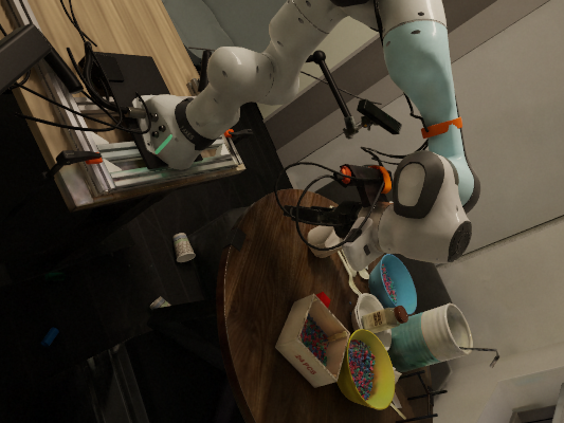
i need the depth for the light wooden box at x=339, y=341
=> ~3.5 feet
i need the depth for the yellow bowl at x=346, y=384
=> ~3.4 feet
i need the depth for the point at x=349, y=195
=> ~8.1 feet
